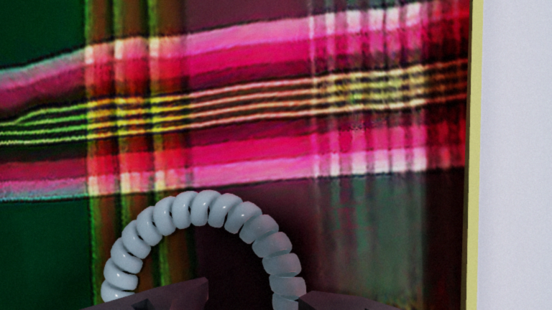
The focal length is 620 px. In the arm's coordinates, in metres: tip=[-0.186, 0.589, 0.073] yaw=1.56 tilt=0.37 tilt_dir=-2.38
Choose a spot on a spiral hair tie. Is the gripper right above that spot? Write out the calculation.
Spiral hair tie: at (254, 217)
Where the gripper would land: (279, 296)
Error right in the picture ~ -0.008 m
Error up in the picture ~ 0.019 m
Picture right, in the arm's axes = (cos(yaw), sin(yaw)) = (cos(1.56), sin(1.56)) = (0.011, 1.000)
Picture up, in the arm's axes = (-sin(yaw), cos(yaw)) = (-1.000, 0.011)
Move = error right * picture right + error up * picture up = -0.008 * (0.011, 1.000) + 0.019 * (-1.000, 0.011) = (-0.019, -0.008) m
New position = tip + move = (-0.186, 0.589) + (-0.019, -0.008) = (-0.205, 0.581) m
Length of the move = sqrt((-0.019)**2 + (-0.008)**2) = 0.021 m
Lined up (within 0.02 m)? 0.021 >= 0.02, so no
